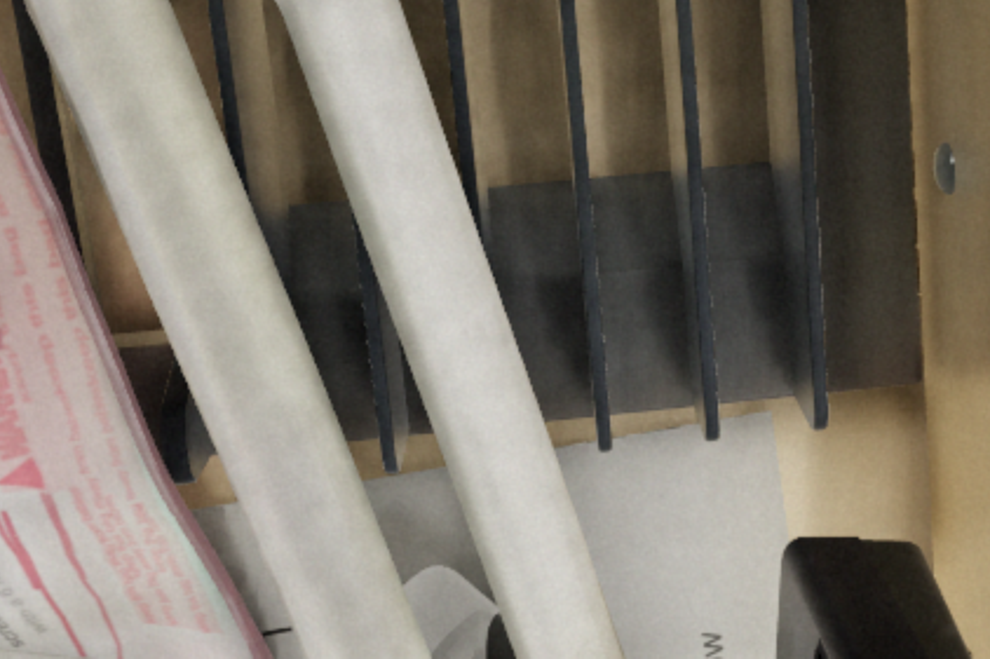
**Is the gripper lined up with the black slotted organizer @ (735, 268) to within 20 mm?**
Yes

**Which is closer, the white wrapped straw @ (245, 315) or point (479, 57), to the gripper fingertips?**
white wrapped straw @ (245, 315)

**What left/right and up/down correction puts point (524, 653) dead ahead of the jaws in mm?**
left: 33, down: 44

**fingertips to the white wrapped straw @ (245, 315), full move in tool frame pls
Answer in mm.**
left: 72, up: 12, forward: 75

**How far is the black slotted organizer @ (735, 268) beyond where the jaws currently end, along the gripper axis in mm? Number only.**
117

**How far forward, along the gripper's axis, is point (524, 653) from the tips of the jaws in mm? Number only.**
84

